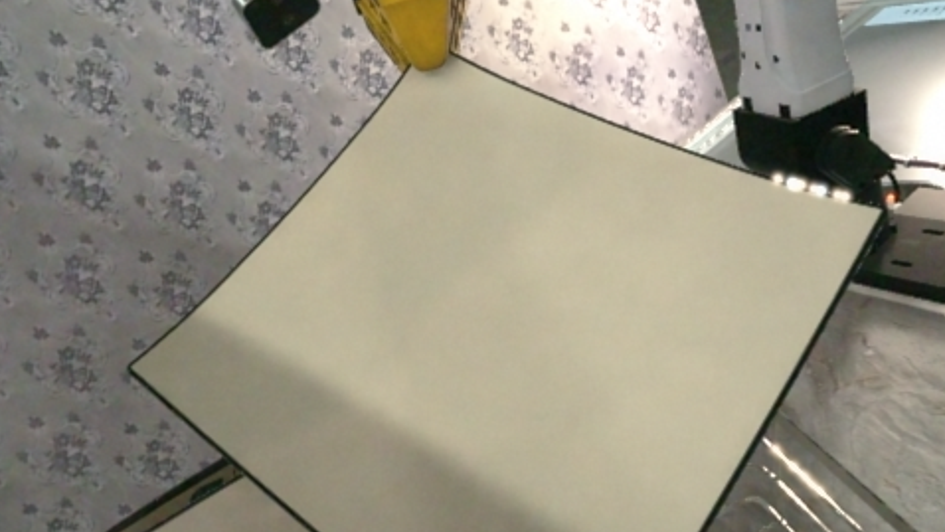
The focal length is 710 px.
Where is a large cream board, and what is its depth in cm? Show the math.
Pixel: (495, 248)
Edge pixels: (338, 153), (735, 485)
Apparent size = sqrt((735 - 338)^2 + (485 - 153)^2) = 518 px
Physical size ≈ 21.6 cm
Depth = focal length * physical size / apparent size = 710 * 21.6 / 518 = 29.6 cm
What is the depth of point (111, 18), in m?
0.619
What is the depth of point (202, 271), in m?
0.704
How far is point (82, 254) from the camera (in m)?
0.653
